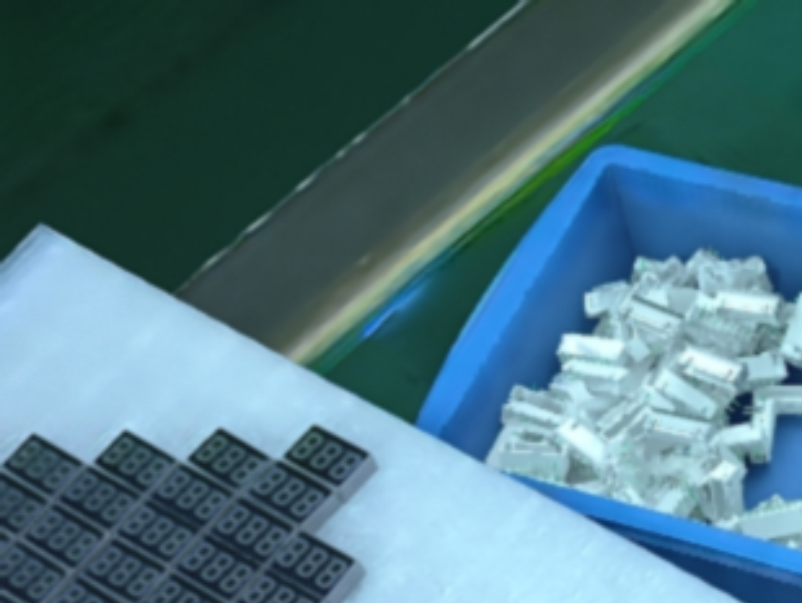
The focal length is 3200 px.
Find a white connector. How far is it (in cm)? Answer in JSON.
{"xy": [673, 327], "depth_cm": 96.6}
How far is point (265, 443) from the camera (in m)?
0.923
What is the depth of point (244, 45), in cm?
224.2
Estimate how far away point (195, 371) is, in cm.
94.6
